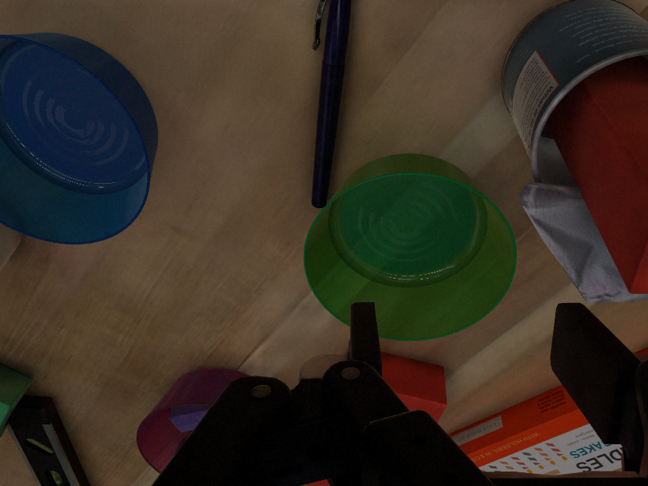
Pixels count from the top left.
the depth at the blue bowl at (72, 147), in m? Roughly 0.345 metres from the viewpoint.
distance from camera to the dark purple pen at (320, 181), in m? 0.332 metres, roughly.
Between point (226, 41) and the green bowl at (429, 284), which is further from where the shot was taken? The green bowl at (429, 284) sits farther back.
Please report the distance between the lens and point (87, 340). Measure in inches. 17.8 inches, roughly.
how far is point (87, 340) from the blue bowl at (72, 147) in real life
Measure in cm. 17.6 centimetres
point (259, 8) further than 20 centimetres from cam yes
